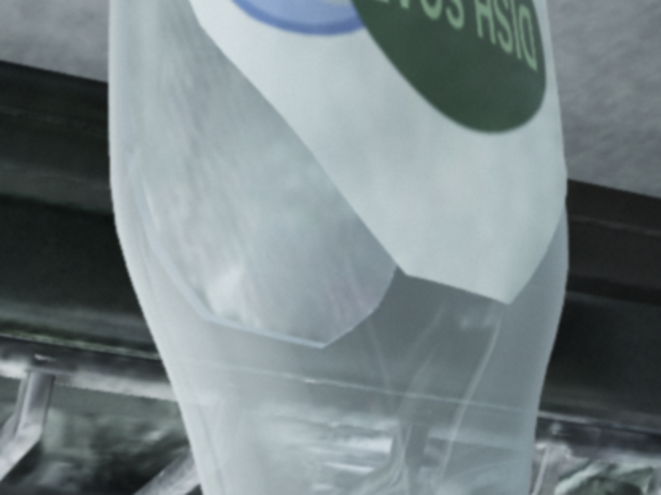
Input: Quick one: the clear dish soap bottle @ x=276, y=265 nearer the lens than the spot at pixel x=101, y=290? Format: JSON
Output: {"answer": true}
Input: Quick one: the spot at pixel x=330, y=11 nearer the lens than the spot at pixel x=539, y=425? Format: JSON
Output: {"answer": true}
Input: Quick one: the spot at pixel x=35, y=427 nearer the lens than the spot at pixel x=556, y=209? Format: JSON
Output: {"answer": false}
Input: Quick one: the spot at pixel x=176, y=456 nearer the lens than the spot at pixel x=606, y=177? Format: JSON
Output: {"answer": false}
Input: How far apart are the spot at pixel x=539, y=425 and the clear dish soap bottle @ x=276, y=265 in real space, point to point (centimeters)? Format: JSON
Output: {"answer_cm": 26.4}
